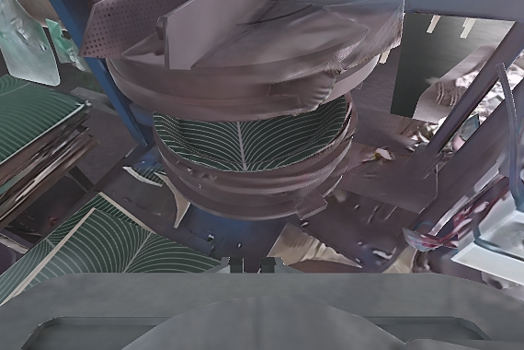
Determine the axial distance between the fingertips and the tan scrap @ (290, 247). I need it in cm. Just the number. 27.7
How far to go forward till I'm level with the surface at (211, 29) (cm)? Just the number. 1.5
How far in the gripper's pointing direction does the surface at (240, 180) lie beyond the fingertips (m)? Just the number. 0.135
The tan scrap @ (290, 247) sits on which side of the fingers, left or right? right
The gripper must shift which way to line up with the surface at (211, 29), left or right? left
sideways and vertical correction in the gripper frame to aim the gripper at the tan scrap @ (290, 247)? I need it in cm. right 7.9; down 7.4
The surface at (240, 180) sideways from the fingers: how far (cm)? left 1.1
